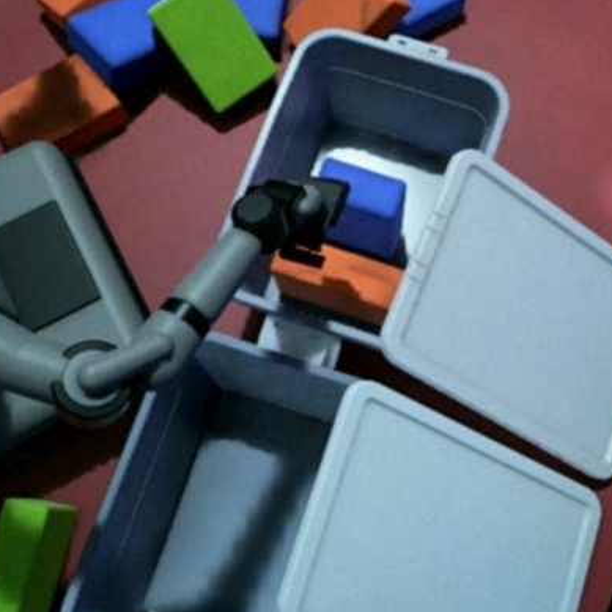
<question>Distance of the orange block at (55,112) from the lens?</question>
<answer>~1.66 metres.</answer>
<question>Depth to the green block at (40,546), please.</question>
<answer>~1.40 metres.</answer>
<question>Which is farther from the spot the photo was taken from, the point at (115,364) or the point at (24,559)?</question>
<answer>The point at (24,559).</answer>
